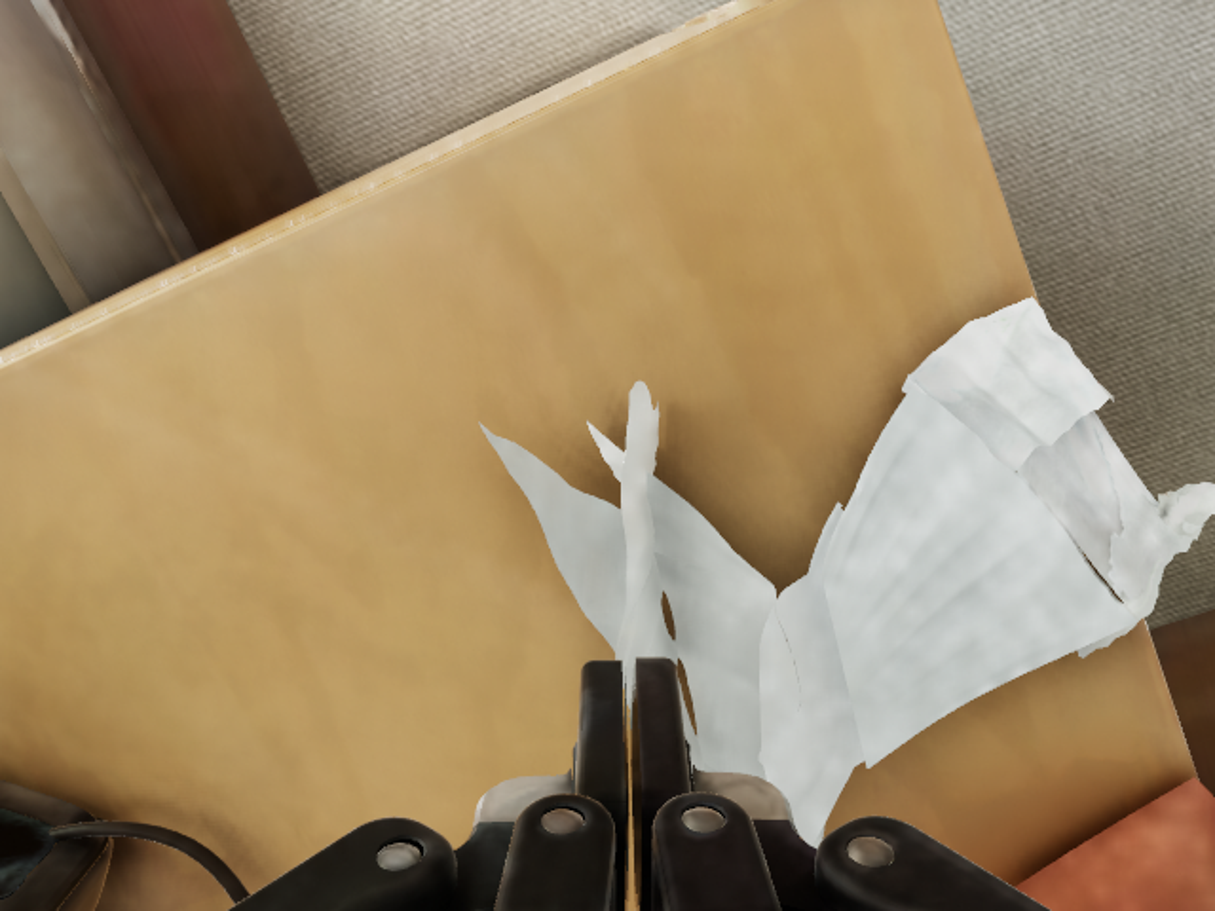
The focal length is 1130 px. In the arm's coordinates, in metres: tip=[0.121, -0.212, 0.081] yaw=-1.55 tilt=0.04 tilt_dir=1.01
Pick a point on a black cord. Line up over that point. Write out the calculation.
Black cord: at (209, 862)
Spot straight below the gripper: (629, 636)
Gap right in the picture ≈ -0.094 m
Gap up in the picture ≈ -0.070 m
Picture right, in the arm's axes = (cos(yaw), sin(yaw)) = (cos(-1.55), sin(-1.55)) = (0.021, -1.000)
Picture up, in the arm's axes = (-sin(yaw), cos(yaw)) = (1.000, 0.021)
Move = gap right × picture right + gap up × picture up = -0.094 × (0.021, -1.000) + (-0.070) × (1.000, 0.021) = (-0.072, 0.093) m
New position = tip + move = (0.121, -0.212) + (-0.072, 0.093) = (0.049, -0.119) m
Distance to move = √((-0.072)² + 0.093²) = 0.118 m
Already lined up (within 0.02 m)? 0.118 ≥ 0.02, so no
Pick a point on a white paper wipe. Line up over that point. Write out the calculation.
White paper wipe: at (942, 606)
Spot straight below the gripper: (629, 636)
Gap right in the picture ≈ 0.060 m
Gap up in the picture ≈ -0.001 m
Picture right, in the arm's axes = (cos(yaw), sin(yaw)) = (cos(-1.55), sin(-1.55)) = (0.021, -1.000)
Picture up, in the arm's axes = (-sin(yaw), cos(yaw)) = (1.000, 0.021)
Move = gap right × picture right + gap up × picture up = 0.060 × (0.021, -1.000) + (-0.001) × (1.000, 0.021) = (0.000, -0.060) m
New position = tip + move = (0.121, -0.212) + (0.000, -0.060) = (0.121, -0.272) m
Distance to move = √(0.000² + (-0.060)²) = 0.060 m
Already lined up (within 0.02 m)? 0.060 ≥ 0.02, so no
